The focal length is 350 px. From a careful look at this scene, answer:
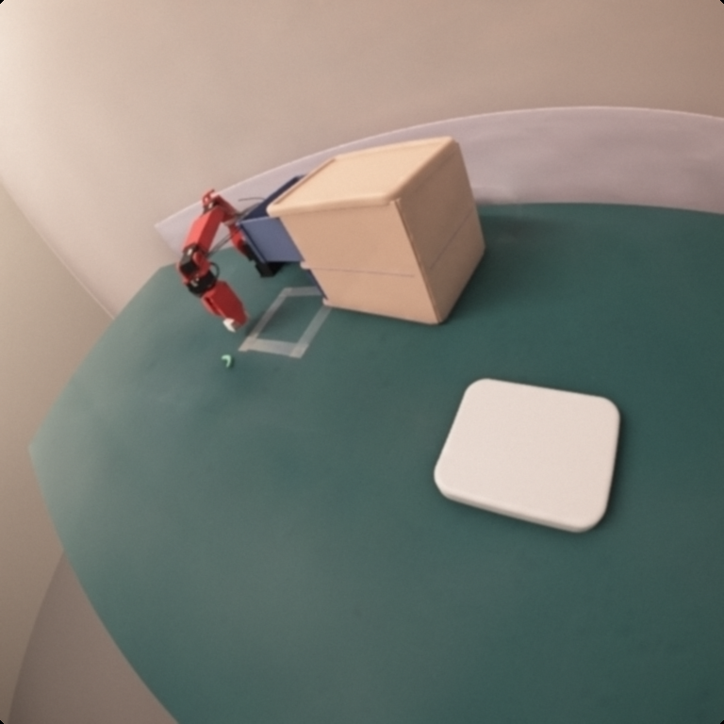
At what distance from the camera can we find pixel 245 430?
1.178 feet

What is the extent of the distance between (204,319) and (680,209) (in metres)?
0.779

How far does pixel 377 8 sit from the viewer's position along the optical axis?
11.11 inches

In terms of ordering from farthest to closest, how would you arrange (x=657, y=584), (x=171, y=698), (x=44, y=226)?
(x=44, y=226)
(x=171, y=698)
(x=657, y=584)

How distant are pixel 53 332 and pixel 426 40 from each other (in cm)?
215.1

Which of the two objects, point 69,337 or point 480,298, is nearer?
point 480,298

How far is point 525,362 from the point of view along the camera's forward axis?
0.280 meters

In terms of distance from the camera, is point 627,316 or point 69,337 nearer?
point 627,316

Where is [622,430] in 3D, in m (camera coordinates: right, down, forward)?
(0.192, 0.050, 0.206)

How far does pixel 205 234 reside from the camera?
408 millimetres

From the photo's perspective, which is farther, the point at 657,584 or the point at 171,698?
the point at 171,698

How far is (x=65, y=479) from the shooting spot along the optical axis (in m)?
0.461

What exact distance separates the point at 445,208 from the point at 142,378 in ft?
1.832

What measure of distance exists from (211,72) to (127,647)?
822mm

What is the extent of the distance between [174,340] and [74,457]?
0.310 metres

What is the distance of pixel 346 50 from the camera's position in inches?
13.68

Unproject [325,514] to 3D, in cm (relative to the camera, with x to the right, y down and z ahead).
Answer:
(-2.9, 12.2, 26.3)

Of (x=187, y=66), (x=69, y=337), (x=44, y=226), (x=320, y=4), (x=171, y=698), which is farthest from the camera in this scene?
(x=69, y=337)

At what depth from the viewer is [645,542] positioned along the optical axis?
152 millimetres

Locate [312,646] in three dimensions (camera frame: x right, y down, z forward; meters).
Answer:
(-0.035, 0.204, 0.192)

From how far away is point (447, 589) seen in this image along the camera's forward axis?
192 millimetres

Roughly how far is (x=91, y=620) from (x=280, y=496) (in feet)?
6.147

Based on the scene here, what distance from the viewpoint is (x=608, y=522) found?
17.3 centimetres
